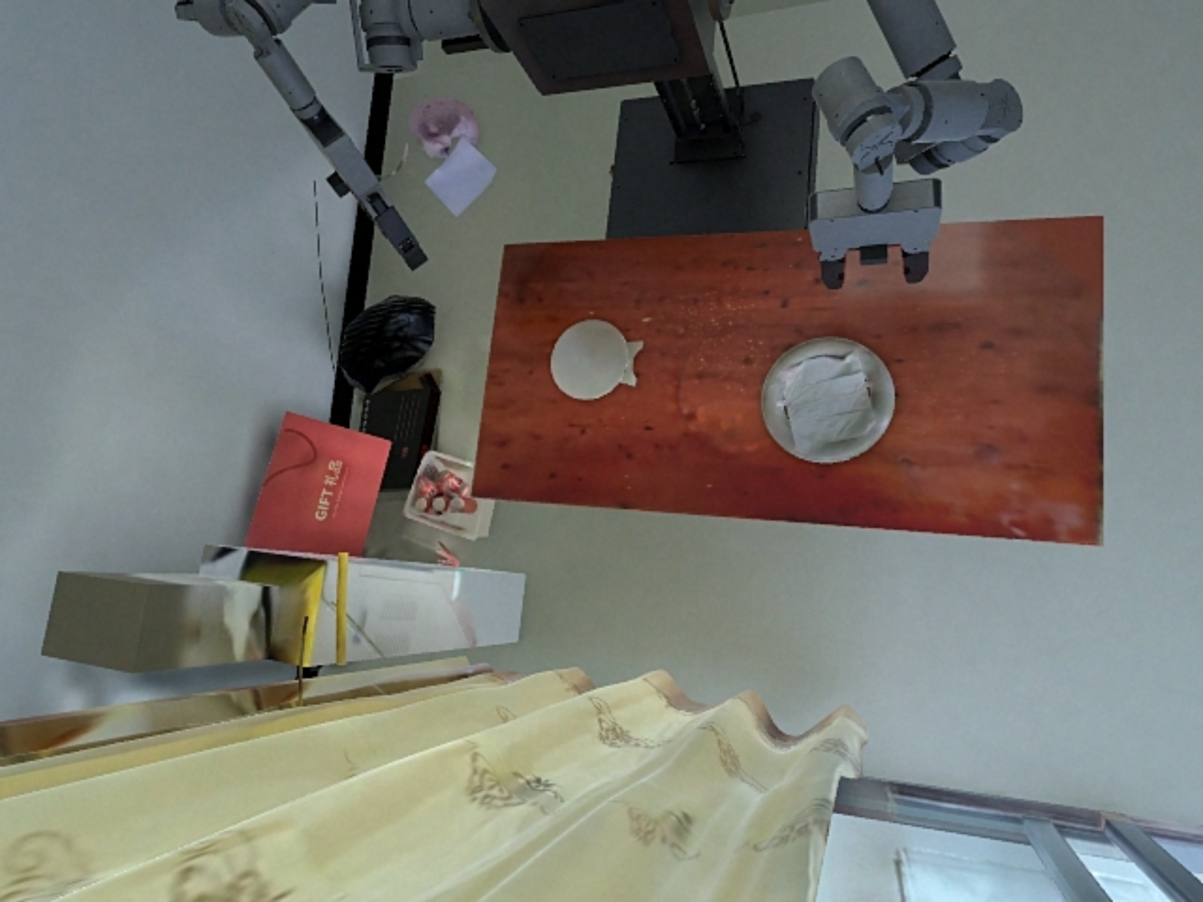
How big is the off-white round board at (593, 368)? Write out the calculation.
Real size ≈ 17.1 cm
Edges: (588, 400), (601, 321)
Size in the image = sqrt((601 - 588)^2 + (400 - 321)^2) = 80 px
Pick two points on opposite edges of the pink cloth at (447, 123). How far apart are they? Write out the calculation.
Real size ≈ 23.3 cm
Edges: (415, 139), (471, 112)
Size in the image = sqrt((471 - 415)^2 + (139 - 112)^2) = 62 px
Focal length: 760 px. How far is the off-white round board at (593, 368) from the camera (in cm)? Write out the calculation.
Distance = focal length * real size / size in the image = 760 * 17.1 / 80 = 162.5 cm
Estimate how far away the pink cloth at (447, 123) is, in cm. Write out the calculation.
Distance = focal length * real size / size in the image = 760 * 23.3 / 62 = 285.6 cm
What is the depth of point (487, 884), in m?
0.750
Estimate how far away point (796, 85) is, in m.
1.922
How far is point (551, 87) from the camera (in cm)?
137.7
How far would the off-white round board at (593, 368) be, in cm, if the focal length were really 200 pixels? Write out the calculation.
Distance = focal length * real size / size in the image = 200 * 17.1 / 80 = 42.8 cm
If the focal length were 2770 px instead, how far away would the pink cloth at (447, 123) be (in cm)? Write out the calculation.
Distance = focal length * real size / size in the image = 2770 * 23.3 / 62 = 1041.0 cm
